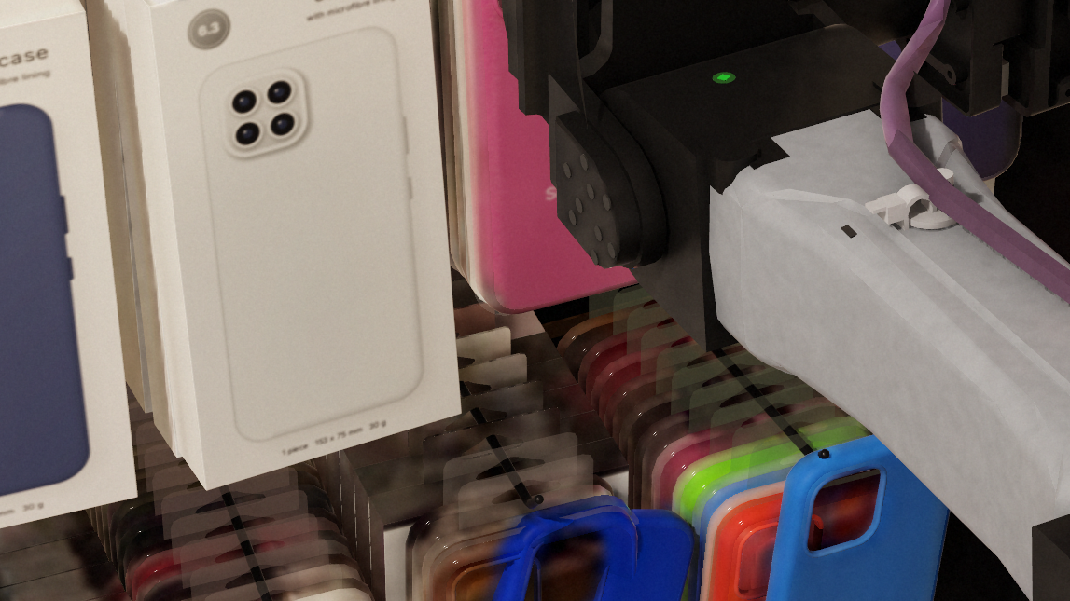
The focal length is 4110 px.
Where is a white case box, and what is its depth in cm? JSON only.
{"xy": [319, 106], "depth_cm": 126.1}
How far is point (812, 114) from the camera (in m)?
1.023
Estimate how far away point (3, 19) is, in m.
1.224
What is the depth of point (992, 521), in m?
0.930
